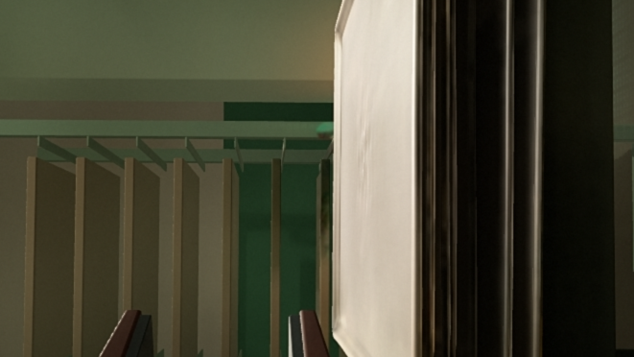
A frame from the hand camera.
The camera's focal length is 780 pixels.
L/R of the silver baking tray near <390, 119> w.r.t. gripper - Right.
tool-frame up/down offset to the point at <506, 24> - Up: 3 in.
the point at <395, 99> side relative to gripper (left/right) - Right.
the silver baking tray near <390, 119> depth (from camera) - 19 in.
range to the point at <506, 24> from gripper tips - 10 in.
